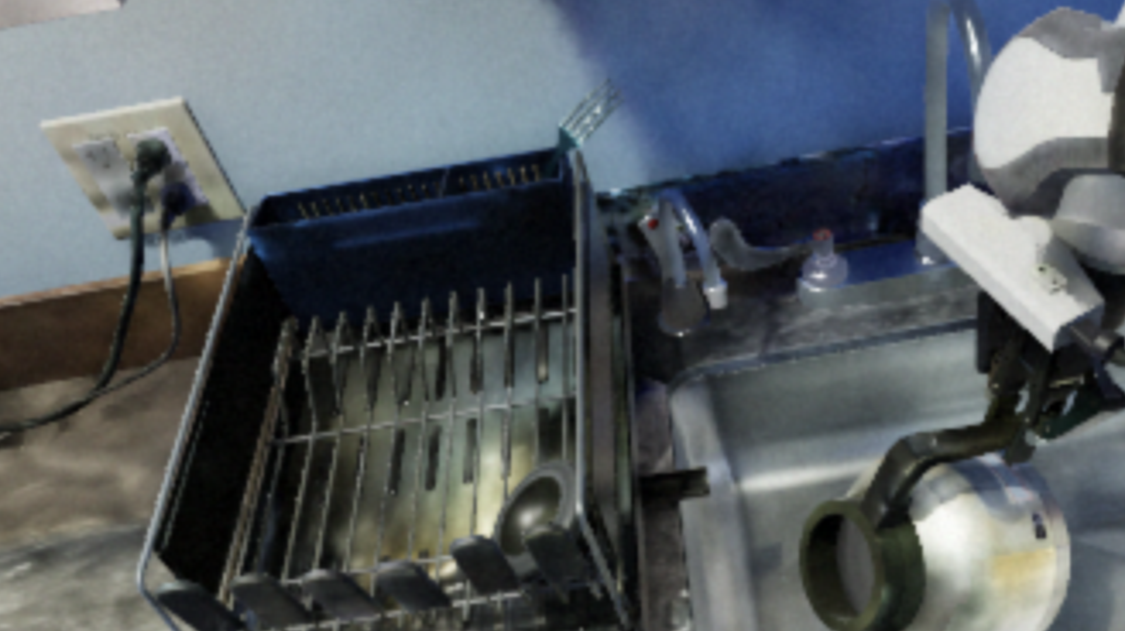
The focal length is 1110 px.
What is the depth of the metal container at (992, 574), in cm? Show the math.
True size: about 20.0 cm
Opposite edges: (799, 573), (1063, 521)
Size in the image = sqrt((1063 - 799)^2 + (573 - 521)^2) = 269 px
Distance from the camera = focal length * true size / size in the image = 1110 * 20.0 / 269 = 82.5 cm
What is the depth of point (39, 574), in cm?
91.0
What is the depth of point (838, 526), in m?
0.865
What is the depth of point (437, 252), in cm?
91.5
